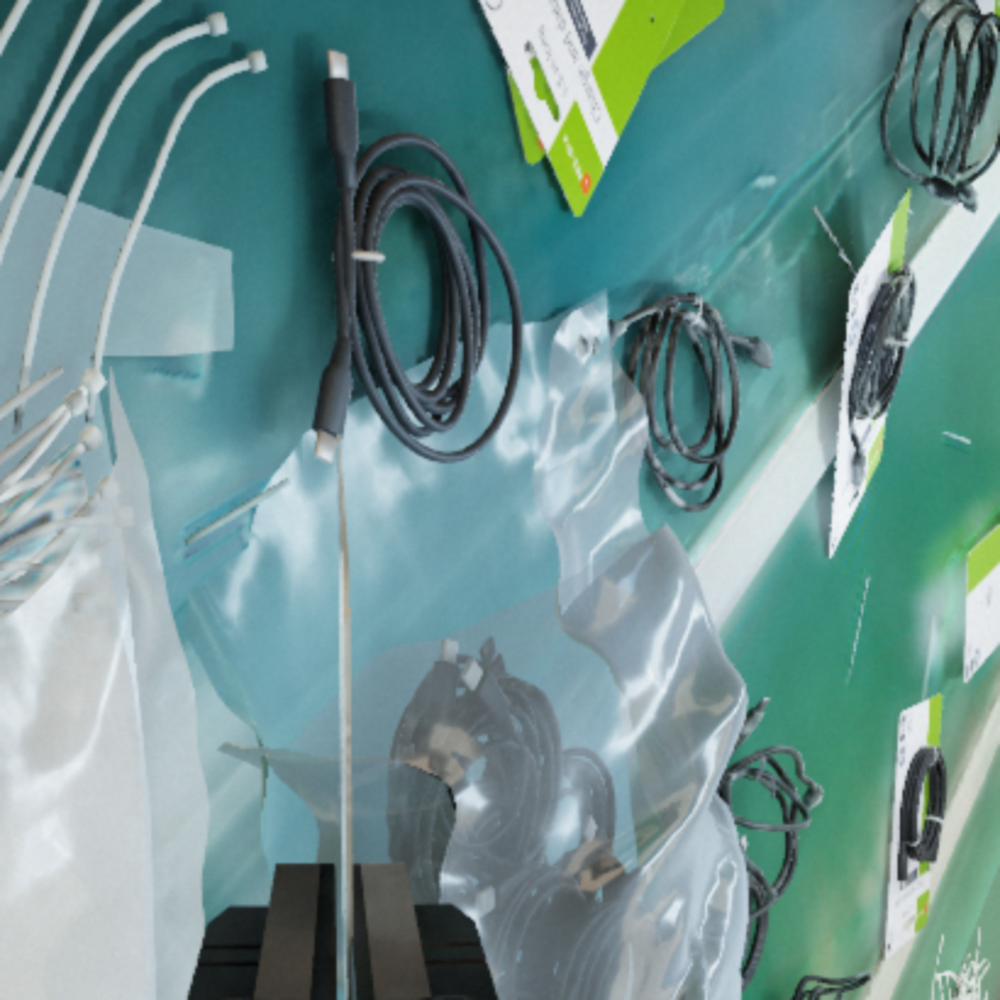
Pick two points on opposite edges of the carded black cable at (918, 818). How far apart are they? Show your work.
Real size ≈ 17.8 cm
Endpoints: (911, 936), (926, 700)
Apparent size = √((926 − 911)² + (936 − 700)²) = 236 px
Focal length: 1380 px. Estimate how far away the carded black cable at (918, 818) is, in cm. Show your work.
Depth = focal length × real size ÷ apparent size = 1380 × 17.8 ÷ 236 = 104.1 cm
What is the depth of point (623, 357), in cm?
55.6
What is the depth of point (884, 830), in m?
0.96
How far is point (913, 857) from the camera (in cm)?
99.4
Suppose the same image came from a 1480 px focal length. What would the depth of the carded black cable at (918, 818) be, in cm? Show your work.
Depth = focal length × real size ÷ apparent size = 1480 × 17.8 ÷ 236 = 111.6 cm
